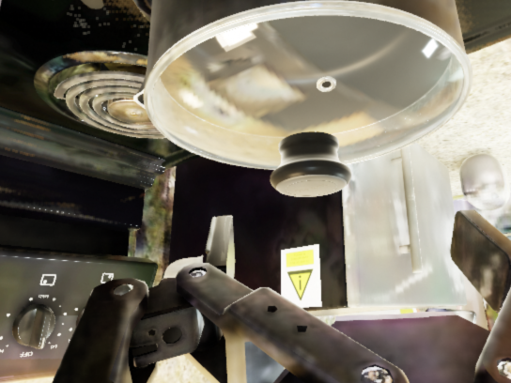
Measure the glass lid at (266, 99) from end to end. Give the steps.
Actual span ~ 19.9 cm
Endpoints: (143, 99), (466, 99)
Span in the image = 466 - 143 = 323 px
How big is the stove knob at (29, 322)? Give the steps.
Actual span ~ 4.3 cm
Endpoints: (16, 316), (50, 333)
Span in the image = sqrt((50 - 16)**2 + (333 - 316)**2) = 38 px
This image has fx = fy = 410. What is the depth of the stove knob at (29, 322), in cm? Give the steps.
Distance from the camera = focal length * actual span / span in the image = 410 * 4.3 / 38 = 46.4 cm
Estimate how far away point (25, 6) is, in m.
0.31
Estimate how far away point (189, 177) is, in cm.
69.5
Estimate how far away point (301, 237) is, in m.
0.51
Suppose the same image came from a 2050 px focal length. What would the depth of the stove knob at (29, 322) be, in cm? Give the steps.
Distance from the camera = focal length * actual span / span in the image = 2050 * 4.3 / 38 = 232.0 cm
